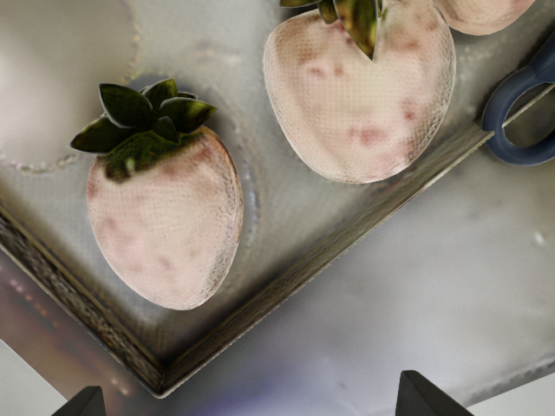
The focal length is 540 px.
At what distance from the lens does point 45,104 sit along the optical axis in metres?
0.197

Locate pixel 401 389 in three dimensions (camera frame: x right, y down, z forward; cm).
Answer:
(2.5, 3.6, 10.7)

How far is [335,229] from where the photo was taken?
0.707 feet

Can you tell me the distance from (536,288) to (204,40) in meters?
0.171

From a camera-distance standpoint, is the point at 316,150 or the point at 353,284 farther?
the point at 353,284

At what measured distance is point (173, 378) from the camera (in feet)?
0.715

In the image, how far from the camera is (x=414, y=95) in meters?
0.167

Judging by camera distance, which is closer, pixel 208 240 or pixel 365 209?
pixel 208 240

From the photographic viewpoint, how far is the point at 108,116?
0.165 m

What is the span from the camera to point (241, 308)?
0.221 meters

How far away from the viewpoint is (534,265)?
227mm

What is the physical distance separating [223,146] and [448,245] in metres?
0.107

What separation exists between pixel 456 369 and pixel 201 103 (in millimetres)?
164

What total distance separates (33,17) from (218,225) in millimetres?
102

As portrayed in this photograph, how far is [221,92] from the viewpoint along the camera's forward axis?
0.654 ft

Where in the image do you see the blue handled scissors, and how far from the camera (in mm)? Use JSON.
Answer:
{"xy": [534, 70], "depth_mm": 188}

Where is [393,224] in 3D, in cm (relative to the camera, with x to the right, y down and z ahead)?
(4.7, 0.7, 21.9)

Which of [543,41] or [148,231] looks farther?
[543,41]
